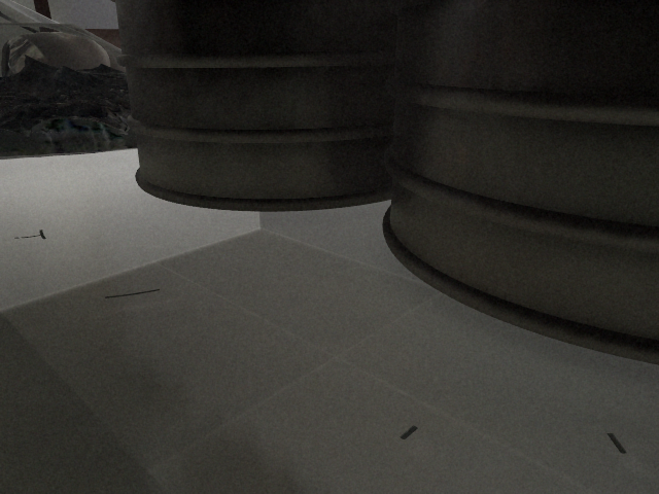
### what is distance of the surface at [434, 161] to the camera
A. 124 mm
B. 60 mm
A.

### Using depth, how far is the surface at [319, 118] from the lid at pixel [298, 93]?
12 mm

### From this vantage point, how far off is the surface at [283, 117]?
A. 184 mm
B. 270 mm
A.

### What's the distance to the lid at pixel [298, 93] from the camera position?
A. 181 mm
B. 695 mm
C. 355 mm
A.

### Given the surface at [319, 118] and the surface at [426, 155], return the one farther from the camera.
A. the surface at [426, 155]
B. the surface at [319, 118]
B.

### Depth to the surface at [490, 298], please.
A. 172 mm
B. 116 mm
B.

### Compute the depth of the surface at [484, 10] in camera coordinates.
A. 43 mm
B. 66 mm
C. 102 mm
C.

